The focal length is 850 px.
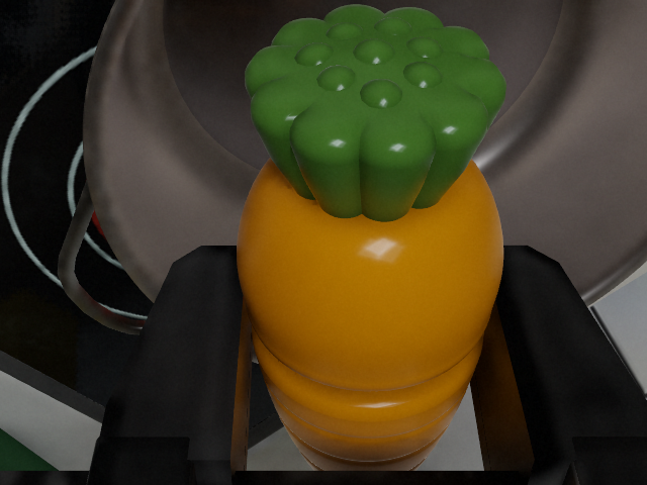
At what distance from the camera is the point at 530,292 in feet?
0.409

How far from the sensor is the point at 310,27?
106mm

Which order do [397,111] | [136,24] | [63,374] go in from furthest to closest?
[63,374], [136,24], [397,111]

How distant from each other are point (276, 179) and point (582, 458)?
51mm

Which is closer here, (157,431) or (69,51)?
(157,431)

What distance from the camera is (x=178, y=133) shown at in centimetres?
19.7

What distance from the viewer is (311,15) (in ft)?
0.612

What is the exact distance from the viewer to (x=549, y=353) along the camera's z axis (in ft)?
0.379

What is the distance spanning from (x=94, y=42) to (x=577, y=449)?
13.2 cm

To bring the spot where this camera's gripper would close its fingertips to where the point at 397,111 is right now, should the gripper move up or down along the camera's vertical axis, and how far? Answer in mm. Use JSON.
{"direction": "up", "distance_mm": 21}

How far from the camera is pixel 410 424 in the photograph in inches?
4.91

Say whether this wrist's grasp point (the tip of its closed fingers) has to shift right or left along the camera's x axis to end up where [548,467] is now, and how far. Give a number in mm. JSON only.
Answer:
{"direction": "right", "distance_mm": 21}

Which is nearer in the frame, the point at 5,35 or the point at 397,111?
the point at 397,111

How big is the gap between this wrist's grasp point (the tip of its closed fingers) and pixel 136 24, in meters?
0.078

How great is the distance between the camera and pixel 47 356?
0.241 meters

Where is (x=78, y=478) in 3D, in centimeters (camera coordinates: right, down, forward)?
(-3.1, 3.0, 10.8)

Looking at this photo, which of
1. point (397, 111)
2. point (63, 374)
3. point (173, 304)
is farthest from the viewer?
point (63, 374)

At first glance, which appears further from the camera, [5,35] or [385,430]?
[5,35]

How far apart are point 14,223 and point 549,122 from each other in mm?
135

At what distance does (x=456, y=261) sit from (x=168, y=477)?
0.143 feet

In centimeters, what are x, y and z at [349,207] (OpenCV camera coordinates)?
(0.3, -0.4, 10.2)

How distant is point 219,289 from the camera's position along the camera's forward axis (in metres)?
0.124

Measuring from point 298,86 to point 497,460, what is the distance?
0.062 meters

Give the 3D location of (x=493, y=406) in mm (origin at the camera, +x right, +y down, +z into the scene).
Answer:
(25, 24, 125)

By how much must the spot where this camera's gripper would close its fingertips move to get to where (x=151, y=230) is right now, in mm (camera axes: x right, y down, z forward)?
(-40, -9, 25)

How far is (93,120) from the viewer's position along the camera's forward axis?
0.442 ft
